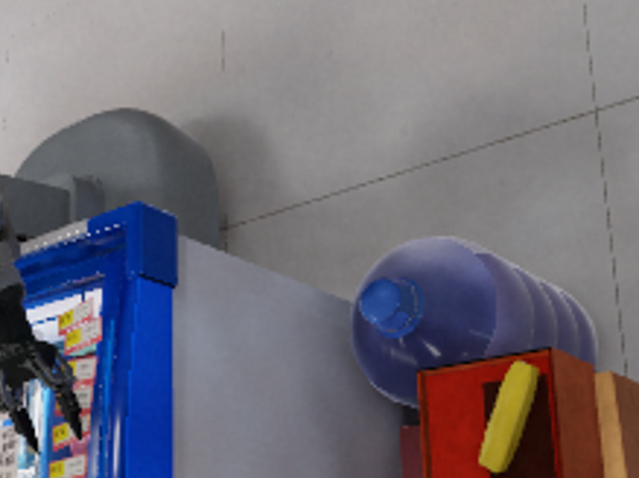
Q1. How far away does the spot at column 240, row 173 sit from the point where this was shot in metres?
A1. 2.37

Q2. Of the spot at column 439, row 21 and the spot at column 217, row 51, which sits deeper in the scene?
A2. spot at column 217, row 51

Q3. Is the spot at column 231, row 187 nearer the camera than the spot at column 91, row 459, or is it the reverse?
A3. spot at column 91, row 459

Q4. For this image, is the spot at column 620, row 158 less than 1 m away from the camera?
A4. no

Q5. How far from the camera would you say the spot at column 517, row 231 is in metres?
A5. 1.96

